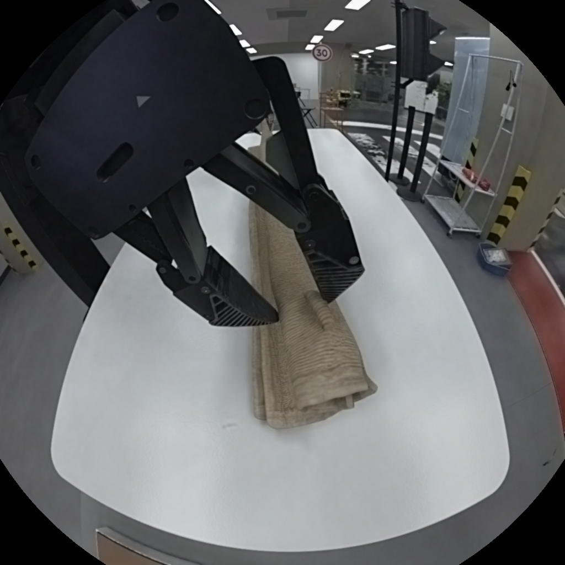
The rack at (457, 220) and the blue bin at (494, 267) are 475 millimetres apart.
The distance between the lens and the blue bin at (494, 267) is 1206 millimetres.
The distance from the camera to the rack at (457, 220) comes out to 1401 millimetres.
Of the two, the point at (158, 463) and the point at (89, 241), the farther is the point at (89, 241).
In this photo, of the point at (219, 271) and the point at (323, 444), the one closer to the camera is the point at (219, 271).
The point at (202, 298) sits 118 millimetres from the camera.
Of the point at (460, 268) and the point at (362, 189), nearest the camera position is the point at (362, 189).
